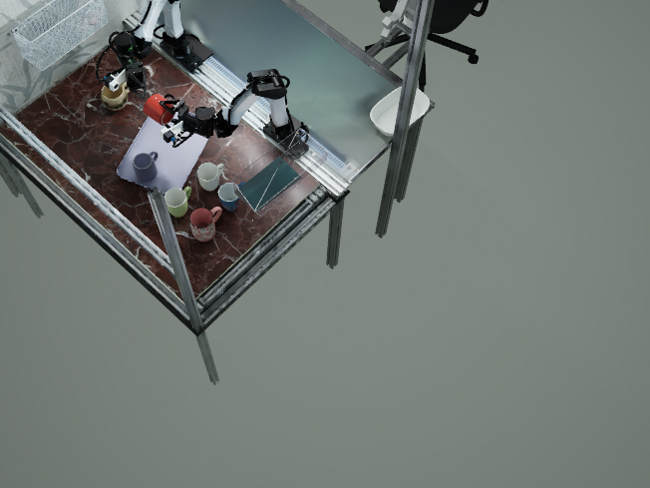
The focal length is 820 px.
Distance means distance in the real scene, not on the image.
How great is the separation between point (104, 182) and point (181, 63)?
620 millimetres

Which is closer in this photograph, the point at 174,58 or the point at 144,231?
the point at 144,231

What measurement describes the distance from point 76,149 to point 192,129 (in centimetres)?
56.0

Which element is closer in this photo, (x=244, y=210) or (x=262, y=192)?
(x=262, y=192)

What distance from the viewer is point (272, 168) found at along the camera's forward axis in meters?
2.822

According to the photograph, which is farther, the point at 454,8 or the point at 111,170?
the point at 454,8

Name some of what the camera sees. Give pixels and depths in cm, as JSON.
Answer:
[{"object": "pink patterned mug", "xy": [205, 219], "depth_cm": 308.2}, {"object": "light green mug", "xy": [173, 202], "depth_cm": 312.2}, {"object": "white mug", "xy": [207, 178], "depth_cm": 317.8}, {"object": "white mesh basket", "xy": [43, 62], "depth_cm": 313.5}, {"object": "red mug", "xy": [163, 114], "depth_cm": 297.5}, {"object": "purple grey mug", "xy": [143, 174], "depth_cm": 312.5}]

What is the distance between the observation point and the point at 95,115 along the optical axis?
331.0 centimetres

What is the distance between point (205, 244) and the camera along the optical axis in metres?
3.072

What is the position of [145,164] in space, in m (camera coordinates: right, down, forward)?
(-0.683, -0.303, 3.116)

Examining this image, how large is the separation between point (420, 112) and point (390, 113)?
0.124 metres

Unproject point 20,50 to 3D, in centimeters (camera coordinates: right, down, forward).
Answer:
(-116.5, -74.0, 314.1)

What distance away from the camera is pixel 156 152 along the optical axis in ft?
10.430

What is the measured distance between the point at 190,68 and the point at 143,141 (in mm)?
385

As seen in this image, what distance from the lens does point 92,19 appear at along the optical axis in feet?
10.431

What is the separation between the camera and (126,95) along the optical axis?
3.280m

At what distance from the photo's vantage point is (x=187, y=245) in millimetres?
3068

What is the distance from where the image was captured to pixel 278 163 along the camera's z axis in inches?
111.46
